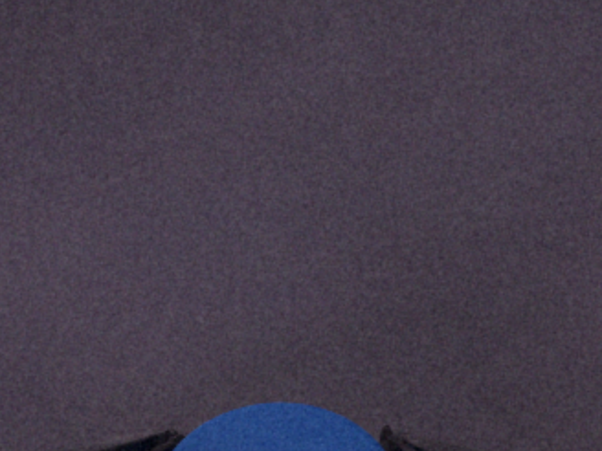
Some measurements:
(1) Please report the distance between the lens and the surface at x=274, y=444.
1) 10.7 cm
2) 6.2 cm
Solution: 1)
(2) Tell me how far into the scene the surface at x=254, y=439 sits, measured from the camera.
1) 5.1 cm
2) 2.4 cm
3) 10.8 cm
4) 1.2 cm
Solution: 3)
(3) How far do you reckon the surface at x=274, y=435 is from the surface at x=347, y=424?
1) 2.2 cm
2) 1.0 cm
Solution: 2)
